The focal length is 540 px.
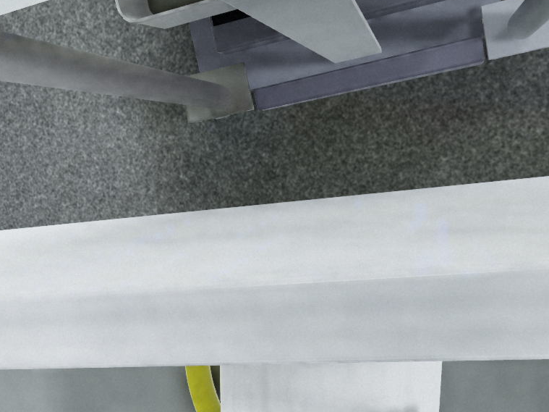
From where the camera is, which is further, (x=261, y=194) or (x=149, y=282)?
(x=261, y=194)

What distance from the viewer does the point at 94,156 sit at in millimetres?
1066

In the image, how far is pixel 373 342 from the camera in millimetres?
100

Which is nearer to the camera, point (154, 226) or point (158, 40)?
point (154, 226)

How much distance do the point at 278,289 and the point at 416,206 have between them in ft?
0.305

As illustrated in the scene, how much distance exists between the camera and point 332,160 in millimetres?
939

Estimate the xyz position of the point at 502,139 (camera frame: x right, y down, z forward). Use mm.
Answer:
(365, -106, 859)

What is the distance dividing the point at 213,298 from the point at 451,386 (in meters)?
0.161

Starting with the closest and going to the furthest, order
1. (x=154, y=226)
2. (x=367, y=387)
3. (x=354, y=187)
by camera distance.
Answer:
1. (x=367, y=387)
2. (x=154, y=226)
3. (x=354, y=187)

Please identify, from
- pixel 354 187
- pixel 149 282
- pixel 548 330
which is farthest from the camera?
pixel 354 187

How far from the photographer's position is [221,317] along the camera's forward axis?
0.108m

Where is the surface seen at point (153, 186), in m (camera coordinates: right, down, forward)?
(-0.229, -0.037, 1.040)

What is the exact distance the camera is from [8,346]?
124mm

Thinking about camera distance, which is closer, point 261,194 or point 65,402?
point 65,402

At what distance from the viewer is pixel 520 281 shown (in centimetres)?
9.2

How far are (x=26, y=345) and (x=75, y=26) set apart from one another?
40.82 inches

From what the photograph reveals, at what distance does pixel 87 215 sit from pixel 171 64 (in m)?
0.343

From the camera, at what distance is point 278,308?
10.5cm

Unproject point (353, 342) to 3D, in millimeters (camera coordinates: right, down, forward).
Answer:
(15, 26, 101)

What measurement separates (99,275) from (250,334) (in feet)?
0.150

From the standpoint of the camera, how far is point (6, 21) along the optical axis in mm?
1080

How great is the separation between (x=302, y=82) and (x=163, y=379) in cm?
66.1

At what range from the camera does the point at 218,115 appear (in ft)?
2.960
